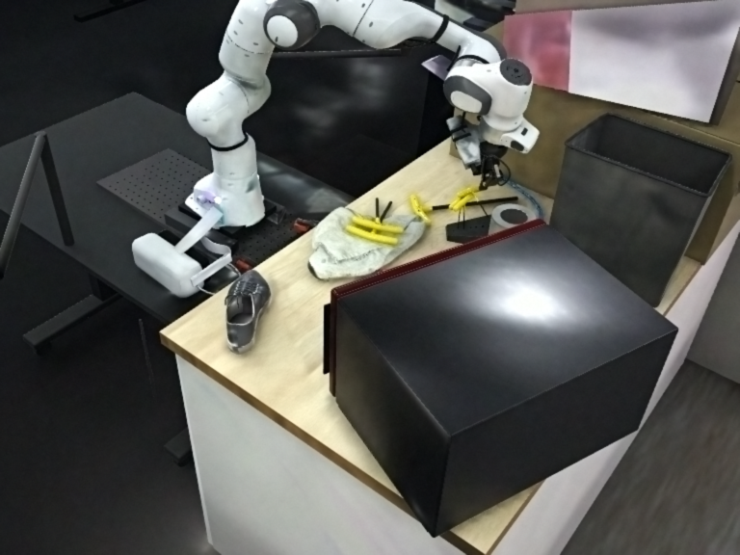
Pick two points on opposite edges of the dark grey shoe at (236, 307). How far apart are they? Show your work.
Physical size ≈ 8.2 cm
Edges: (224, 303), (260, 317)
Size in the image = √((260 − 224)² + (317 − 303)²) = 39 px
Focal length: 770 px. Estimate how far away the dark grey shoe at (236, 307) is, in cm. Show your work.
Distance from the camera = focal length × physical size ÷ size in the image = 770 × 8.2 ÷ 39 = 161.9 cm
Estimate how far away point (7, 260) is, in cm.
136.6
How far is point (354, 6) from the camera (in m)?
1.541
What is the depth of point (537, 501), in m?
1.475
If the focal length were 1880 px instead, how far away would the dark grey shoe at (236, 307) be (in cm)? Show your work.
Distance from the camera = focal length × physical size ÷ size in the image = 1880 × 8.2 ÷ 39 = 395.3 cm
